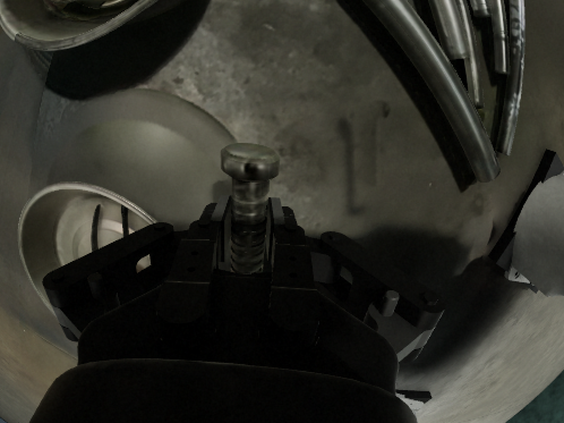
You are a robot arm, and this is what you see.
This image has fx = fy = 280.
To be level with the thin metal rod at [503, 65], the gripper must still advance 7.6 centimeters.
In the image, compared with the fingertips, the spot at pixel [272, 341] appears lower.
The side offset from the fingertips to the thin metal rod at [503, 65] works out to 25.7 centimeters right.
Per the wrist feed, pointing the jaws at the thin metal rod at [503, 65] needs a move up.
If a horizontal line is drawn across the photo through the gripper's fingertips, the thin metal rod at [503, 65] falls above it.
